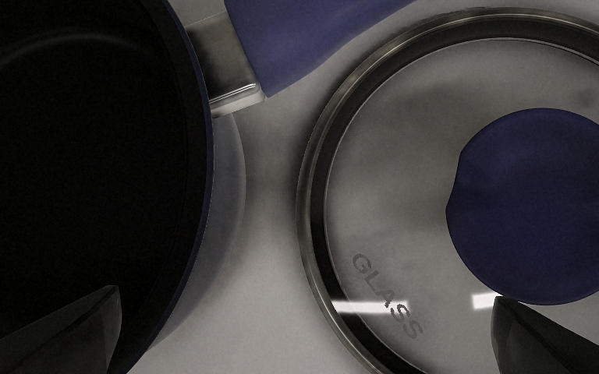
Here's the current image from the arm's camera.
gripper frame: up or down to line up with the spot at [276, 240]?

Down.

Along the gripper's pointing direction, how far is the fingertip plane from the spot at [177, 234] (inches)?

1.0 inches.

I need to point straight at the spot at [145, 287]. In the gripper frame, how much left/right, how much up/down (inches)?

2.8 inches left and 2.1 inches down.

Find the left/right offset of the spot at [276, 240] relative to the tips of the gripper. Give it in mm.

12 millimetres left.

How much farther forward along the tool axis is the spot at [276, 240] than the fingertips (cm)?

10.1 centimetres.

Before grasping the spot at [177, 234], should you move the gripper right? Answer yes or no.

No.

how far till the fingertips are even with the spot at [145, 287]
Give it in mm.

94 millimetres.

